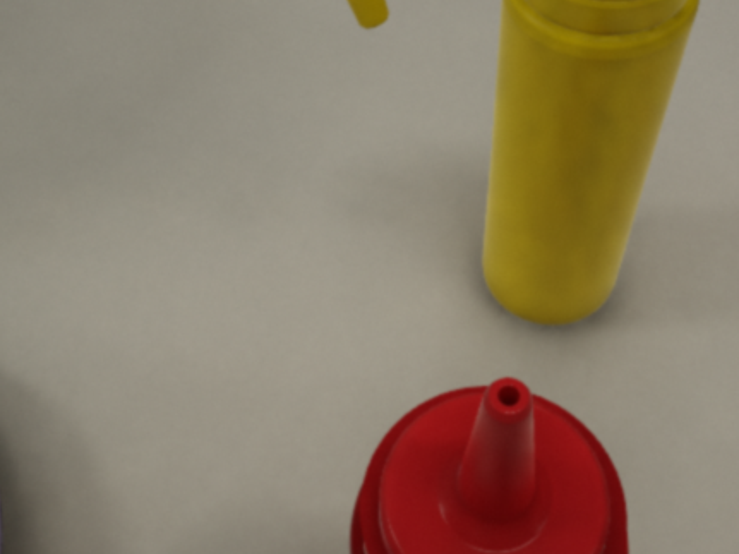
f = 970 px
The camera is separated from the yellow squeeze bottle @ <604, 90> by 23.2 cm.
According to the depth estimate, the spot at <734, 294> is 33.7 cm from the camera.
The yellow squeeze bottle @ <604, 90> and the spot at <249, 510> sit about 16.8 cm from each other.
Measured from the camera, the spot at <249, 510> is 30.6 cm away.
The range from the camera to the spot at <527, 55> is 23.5 cm.
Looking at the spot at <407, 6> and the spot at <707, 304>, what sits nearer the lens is the spot at <707, 304>.
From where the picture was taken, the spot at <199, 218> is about 36.7 cm away.
